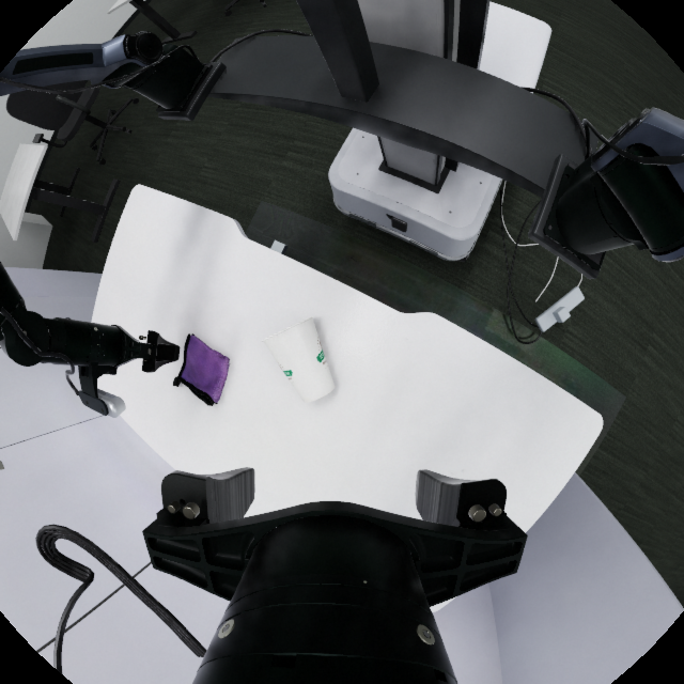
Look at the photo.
The distance separating the white paper cup located at (298,350) and the purple rag located at (203,371) is roughly 9.5 inches.
Between the purple rag located at (203,371) and the white paper cup located at (298,350), the one closer to the camera is the white paper cup.
From the viewpoint of this photo, pixel (286,344) is 16.7 inches away.
Measured from the camera, pixel (493,414) is 17.2 inches away.
